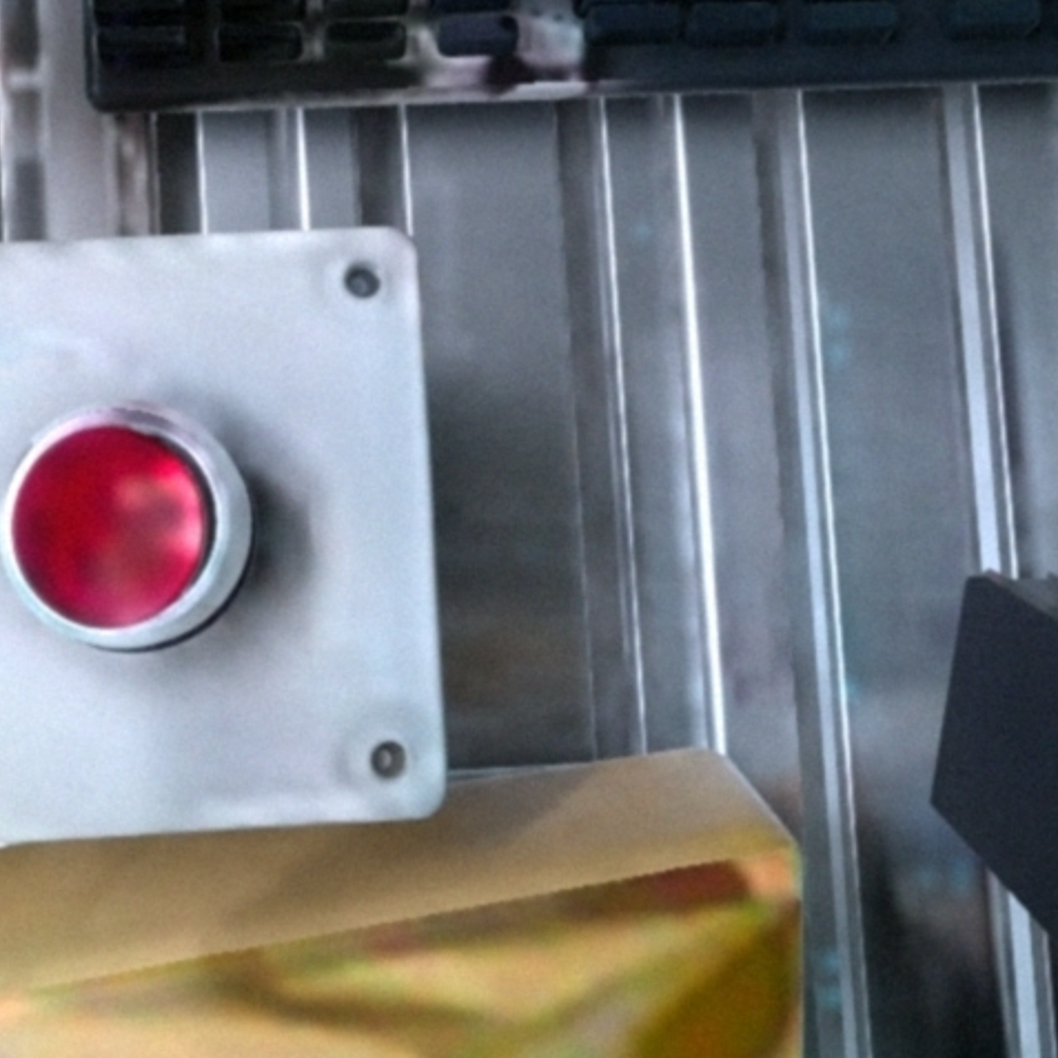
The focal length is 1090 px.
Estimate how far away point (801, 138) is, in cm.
22.1
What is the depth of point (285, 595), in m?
0.133
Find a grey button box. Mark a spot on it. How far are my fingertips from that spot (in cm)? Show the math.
Where the fingertips would meet: pixel (338, 586), depth ≈ 10.9 cm
Grey button box: pixel (236, 435), depth ≈ 13.4 cm
Forward = object depth - fingertip depth = 13.4 - 10.9 = 2.5 cm
Right of the fingertips ≈ -1.4 cm
Down from the fingertips ≈ -1.7 cm
Total distance = √(forward² + right² + down²) = √(2.5² + (-1.4)² + (-1.7)²) = 3.3 cm
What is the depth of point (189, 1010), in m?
0.135
